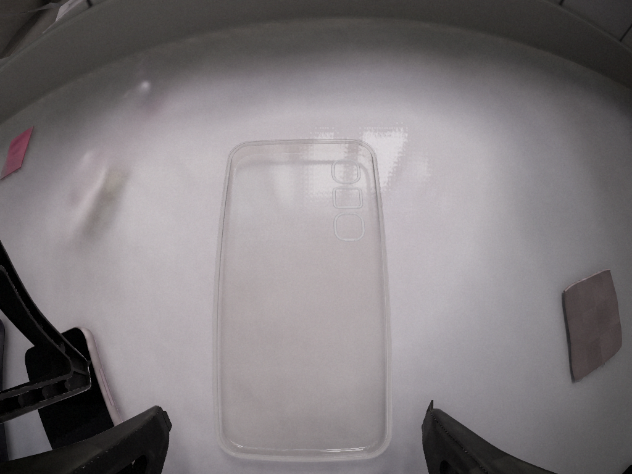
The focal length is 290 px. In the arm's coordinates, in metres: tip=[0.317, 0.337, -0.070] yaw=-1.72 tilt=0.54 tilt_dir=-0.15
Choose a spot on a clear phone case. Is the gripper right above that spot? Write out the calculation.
Clear phone case: pixel (273, 291)
Going straight down, the gripper lands at: (297, 408)
Offset right in the image ≈ -0.011 m
Offset up in the image ≈ 0.053 m
Image right, in the arm's axes = (cos(yaw), sin(yaw)) = (cos(-1.72), sin(-1.72)) = (-0.149, -0.989)
Image up, in the arm's axes = (-sin(yaw), cos(yaw)) = (0.989, -0.149)
Move = offset right × image right + offset up × image up = -0.011 × (-0.149, -0.989) + 0.053 × (0.989, -0.149) = (0.054, 0.003) m
New position = tip + move = (0.317, 0.337) + (0.054, 0.003) = (0.371, 0.340) m
Distance to move = √(0.054² + 0.003²) = 0.054 m
Lined up (within 0.02 m)? 0.054 ≥ 0.02, so no
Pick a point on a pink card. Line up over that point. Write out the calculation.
Pink card: pixel (16, 148)
Going straight down, the gripper lands at: (297, 408)
Offset right in the image ≈ -0.283 m
Offset up in the image ≈ 0.168 m
Image right, in the arm's axes = (cos(yaw), sin(yaw)) = (cos(-1.72), sin(-1.72)) = (-0.149, -0.989)
Image up, in the arm's axes = (-sin(yaw), cos(yaw)) = (0.989, -0.149)
Move = offset right × image right + offset up × image up = -0.283 × (-0.149, -0.989) + 0.168 × (0.989, -0.149) = (0.208, 0.255) m
New position = tip + move = (0.317, 0.337) + (0.208, 0.255) = (0.525, 0.592) m
Distance to move = √(0.208² + 0.255²) = 0.329 m
Already lined up (within 0.02 m)? 0.329 ≥ 0.02, so no
